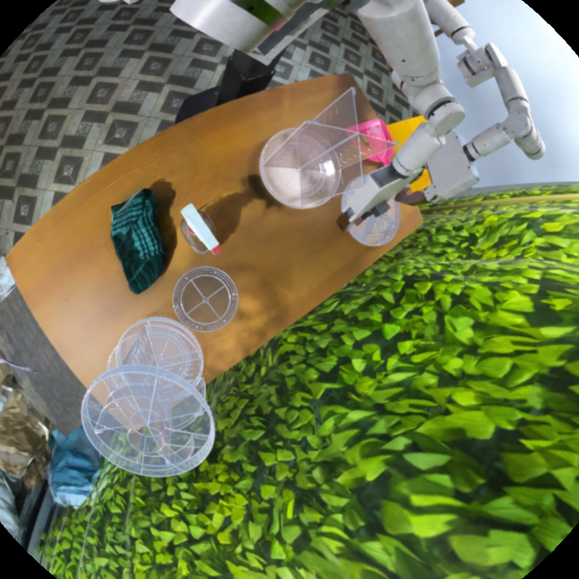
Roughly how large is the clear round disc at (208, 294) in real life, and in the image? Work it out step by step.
Actual span ~ 16.6 cm
Edges: (182, 322), (228, 275)
Span in the image = sqrt((228 - 182)**2 + (322 - 275)**2) = 66 px
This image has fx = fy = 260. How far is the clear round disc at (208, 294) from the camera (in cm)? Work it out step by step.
Distance = focal length * actual span / span in the image = 260 * 16.6 / 66 = 65.4 cm
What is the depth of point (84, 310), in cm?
50.0
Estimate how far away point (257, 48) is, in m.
0.16
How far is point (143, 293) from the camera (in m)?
0.56
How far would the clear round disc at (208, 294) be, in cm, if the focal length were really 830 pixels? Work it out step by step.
Distance = focal length * actual span / span in the image = 830 * 16.6 / 66 = 208.8 cm
